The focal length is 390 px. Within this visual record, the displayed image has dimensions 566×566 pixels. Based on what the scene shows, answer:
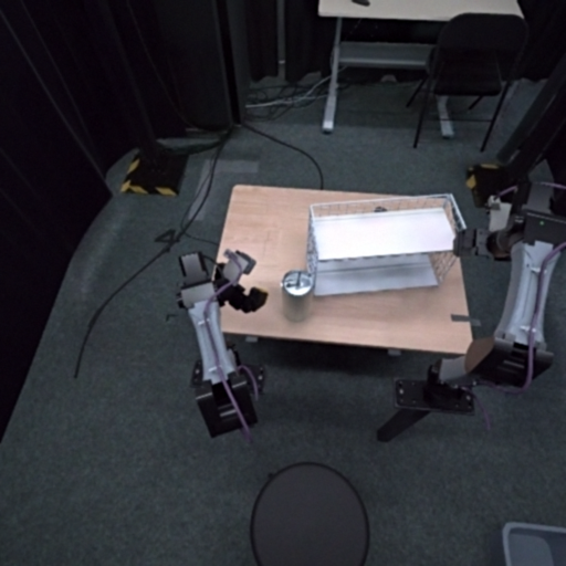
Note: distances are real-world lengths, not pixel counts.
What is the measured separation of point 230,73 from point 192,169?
24.05 inches

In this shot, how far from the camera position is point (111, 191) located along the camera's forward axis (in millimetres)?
2343

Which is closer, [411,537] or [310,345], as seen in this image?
[411,537]

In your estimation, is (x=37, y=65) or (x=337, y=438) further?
(x=37, y=65)

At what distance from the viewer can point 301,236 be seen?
132.8 cm

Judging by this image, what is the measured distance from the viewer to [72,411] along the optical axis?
1679 mm

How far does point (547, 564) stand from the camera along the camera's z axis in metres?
1.382

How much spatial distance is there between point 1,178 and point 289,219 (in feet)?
3.976

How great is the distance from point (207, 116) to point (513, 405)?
2.336m

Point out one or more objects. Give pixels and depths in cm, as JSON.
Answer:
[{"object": "wire rack", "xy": [314, 243], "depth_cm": 107.3}, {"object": "white shelf", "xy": [417, 222], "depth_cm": 109.3}, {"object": "silver steel tumbler", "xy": [301, 308], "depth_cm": 108.4}]

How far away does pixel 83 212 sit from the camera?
2.131 m

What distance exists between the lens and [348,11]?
6.438 ft

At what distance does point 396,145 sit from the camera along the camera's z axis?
2526mm

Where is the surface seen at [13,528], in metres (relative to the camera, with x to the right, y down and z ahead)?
(-1.020, 0.932, 1.460)

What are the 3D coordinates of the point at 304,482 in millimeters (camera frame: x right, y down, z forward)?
(64, 595, 1149)

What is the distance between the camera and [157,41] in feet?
6.773

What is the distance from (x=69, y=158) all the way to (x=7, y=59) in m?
0.497

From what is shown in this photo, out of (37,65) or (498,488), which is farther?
(37,65)
